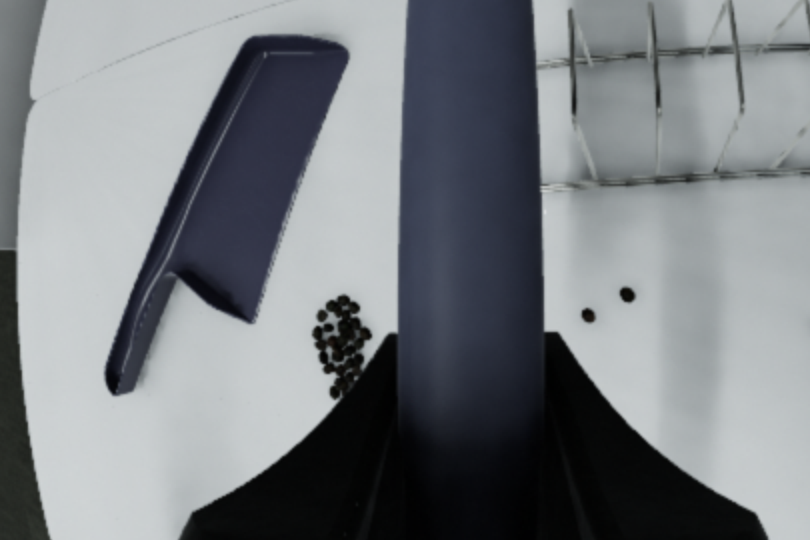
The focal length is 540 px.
TCP to the silver wire rack @ (619, 55) along tool axis: 237 mm
forward gap from the fingertips along the approach axis to the grey purple dustpan @ (259, 191): 277 mm
L/R of the silver wire rack @ (619, 55) w.r.t. gripper: right
left or right from the jaws to the grey purple dustpan @ (259, 191): left
